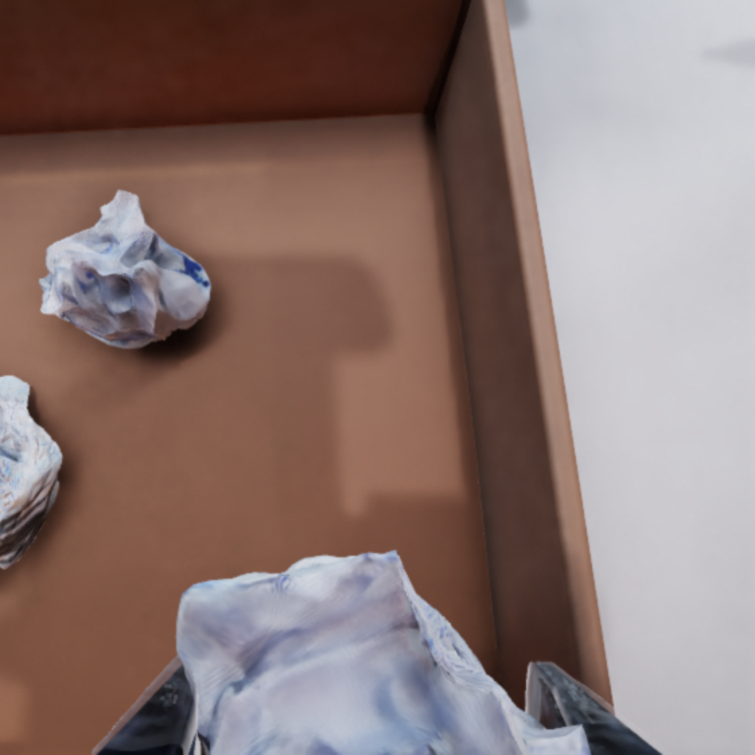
how wide would u say the white paper ball at pixel <164, 290> is Answer: Around 37 mm across.
What distance separates the white paper ball at pixel <164, 290> from the camera? Answer: Looks like 182 mm.
